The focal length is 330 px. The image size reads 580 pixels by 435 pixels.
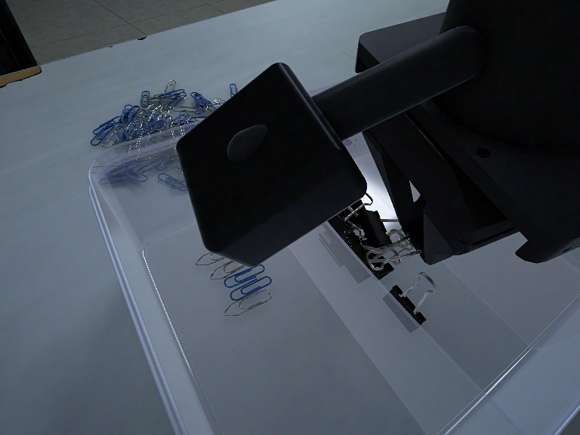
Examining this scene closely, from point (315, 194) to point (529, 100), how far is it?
60 mm

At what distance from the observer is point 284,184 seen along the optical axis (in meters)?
0.075

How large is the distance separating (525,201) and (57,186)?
0.284m

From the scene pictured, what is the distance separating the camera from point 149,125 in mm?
286

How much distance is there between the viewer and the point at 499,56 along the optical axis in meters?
0.082

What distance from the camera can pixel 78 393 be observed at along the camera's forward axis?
166mm

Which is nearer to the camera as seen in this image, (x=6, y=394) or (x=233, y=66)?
(x=6, y=394)

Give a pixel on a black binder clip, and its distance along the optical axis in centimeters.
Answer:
[416,237], 19.5 centimeters

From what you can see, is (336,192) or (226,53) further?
(226,53)

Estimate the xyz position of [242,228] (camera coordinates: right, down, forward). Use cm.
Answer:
(-1.1, 0.3, 7.9)

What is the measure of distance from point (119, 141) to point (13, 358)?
17.7 cm

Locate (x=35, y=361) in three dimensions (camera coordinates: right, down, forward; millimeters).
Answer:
(-132, 75, 174)

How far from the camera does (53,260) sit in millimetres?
210

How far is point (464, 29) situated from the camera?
8.4 centimetres

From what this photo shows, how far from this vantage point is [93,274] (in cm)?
20.7

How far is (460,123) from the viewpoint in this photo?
101 mm

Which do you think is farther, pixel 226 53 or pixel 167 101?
pixel 226 53
